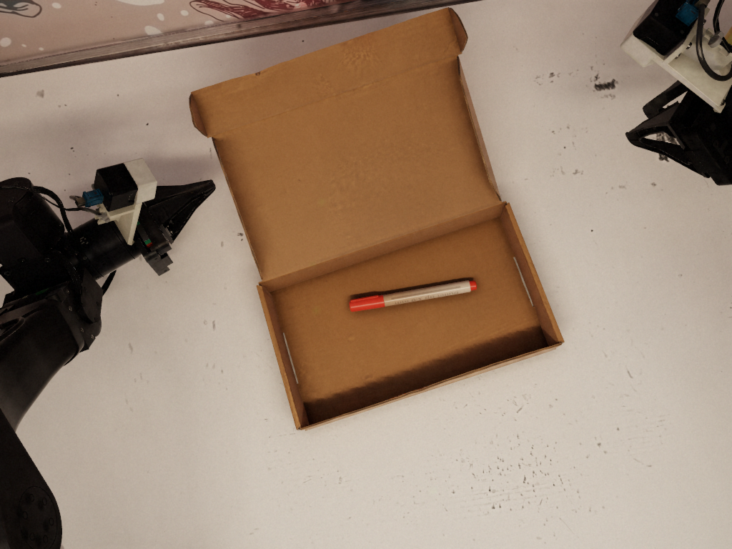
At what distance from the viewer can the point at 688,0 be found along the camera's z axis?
453 millimetres

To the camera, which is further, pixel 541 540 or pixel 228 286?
pixel 228 286

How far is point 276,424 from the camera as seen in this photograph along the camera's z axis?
708 mm

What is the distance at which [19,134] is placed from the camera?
0.820 m

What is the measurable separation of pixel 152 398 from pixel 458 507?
1.154ft

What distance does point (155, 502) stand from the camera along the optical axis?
2.296 ft

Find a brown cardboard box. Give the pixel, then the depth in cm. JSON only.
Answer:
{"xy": [319, 201], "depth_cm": 68.6}

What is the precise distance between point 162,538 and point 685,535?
1.749 feet

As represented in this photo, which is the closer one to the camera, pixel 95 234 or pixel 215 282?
pixel 95 234

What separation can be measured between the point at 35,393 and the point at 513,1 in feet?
2.229

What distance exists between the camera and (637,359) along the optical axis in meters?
0.691

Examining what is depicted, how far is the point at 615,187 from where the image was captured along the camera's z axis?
73.6 centimetres

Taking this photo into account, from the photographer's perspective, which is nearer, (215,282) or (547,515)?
(547,515)

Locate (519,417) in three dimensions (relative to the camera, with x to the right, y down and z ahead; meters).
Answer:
(0.161, 0.150, 0.688)

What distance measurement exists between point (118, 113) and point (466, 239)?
0.458m

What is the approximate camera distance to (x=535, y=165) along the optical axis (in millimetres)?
750

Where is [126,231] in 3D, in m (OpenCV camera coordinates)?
(-0.238, -0.042, 0.649)

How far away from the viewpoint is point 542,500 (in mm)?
667
